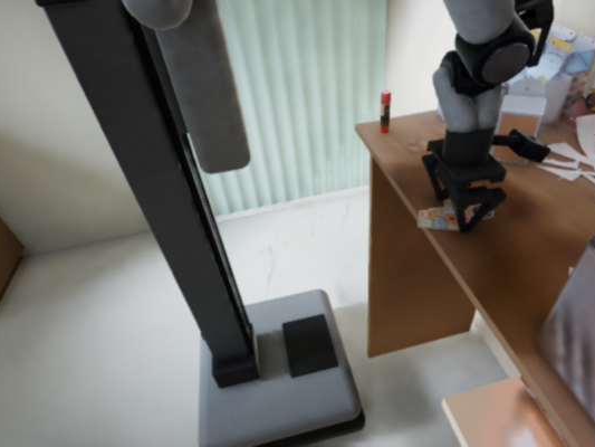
Input: Which is farther out, the spot at pixel <409, 219> or the spot at pixel <192, 180>?
Output: the spot at pixel <409, 219>
Input: Looking at this photo, would you say the spot at pixel <347, 216> is nearer to the camera than the paper offcut at pixel <593, 130>? Write 1 for yes and 0 for no.
Output: 0
Input: The spot at pixel <330, 243> vs the spot at pixel <211, 110>, which is nearer the lens?
Output: the spot at pixel <211, 110>
Input: distance from camera to the spot at pixel <413, 177>? In cm, please.
Output: 64.0 centimetres
